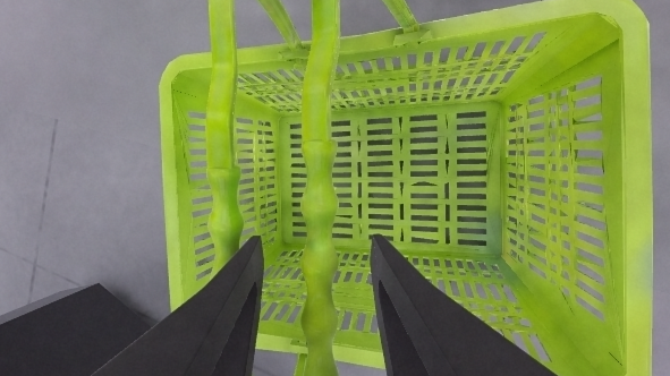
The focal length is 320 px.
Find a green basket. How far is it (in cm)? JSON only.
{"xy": [603, 25], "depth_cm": 19.8}
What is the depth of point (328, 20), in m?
0.10
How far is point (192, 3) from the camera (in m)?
0.49
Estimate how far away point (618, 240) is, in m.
0.20
